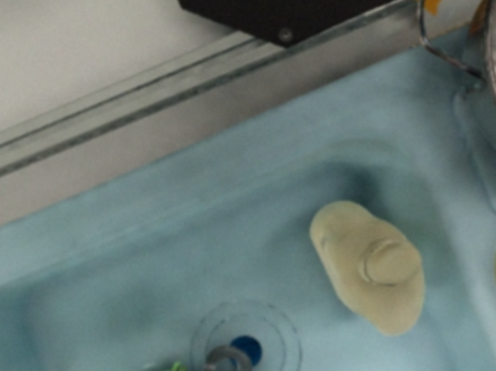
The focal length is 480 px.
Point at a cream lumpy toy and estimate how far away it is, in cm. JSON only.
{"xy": [386, 257], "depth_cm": 15.1}
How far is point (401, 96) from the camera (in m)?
0.184
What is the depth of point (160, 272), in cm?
25.6
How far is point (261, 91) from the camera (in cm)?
28.4
